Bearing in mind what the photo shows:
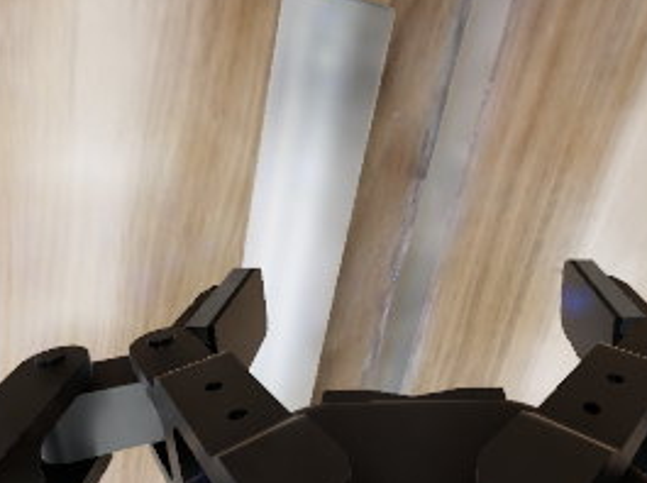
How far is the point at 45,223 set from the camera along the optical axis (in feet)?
1.118

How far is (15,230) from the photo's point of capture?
0.350 m

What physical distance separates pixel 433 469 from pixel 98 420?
0.068 meters

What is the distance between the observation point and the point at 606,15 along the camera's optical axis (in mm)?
200

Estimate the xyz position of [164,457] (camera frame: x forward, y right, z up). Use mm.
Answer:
(108, -28, -41)

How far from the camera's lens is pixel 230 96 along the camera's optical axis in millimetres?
272

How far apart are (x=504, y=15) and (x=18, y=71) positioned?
0.262 metres

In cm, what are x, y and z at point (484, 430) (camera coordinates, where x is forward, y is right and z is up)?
(7.6, 2.5, -2.8)

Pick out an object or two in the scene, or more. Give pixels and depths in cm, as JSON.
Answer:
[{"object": "plastic wrap roll", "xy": [291, 232], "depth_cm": 23.2}]

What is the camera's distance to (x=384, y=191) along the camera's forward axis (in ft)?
0.853

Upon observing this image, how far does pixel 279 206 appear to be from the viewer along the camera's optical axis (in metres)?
0.229

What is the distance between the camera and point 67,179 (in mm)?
324

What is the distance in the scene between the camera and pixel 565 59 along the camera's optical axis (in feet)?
0.692
